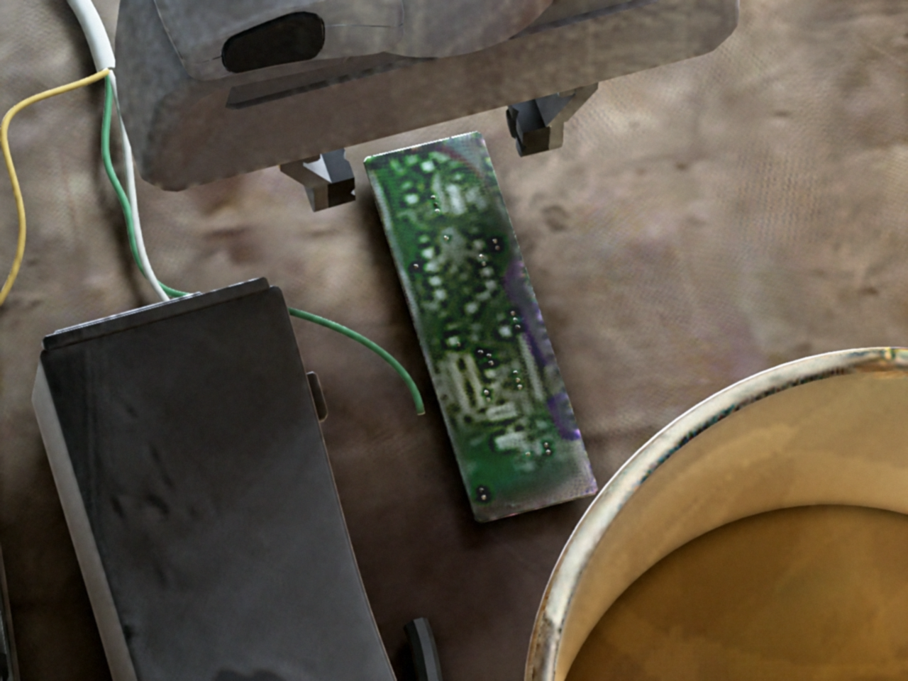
(1) For a two-finger grasp, how wide is the green circuit board in metres? Roughly is fine. Format: JSON
Solution: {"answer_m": 0.04}
(2) From the camera, how far is the black box seen at (216, 409) in metres? Roughly is fine. Format: JSON
Solution: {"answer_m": 1.15}
(3) What's the camera depth reading for the green circuit board in metres? Roughly is fine. Format: JSON
Solution: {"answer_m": 1.24}
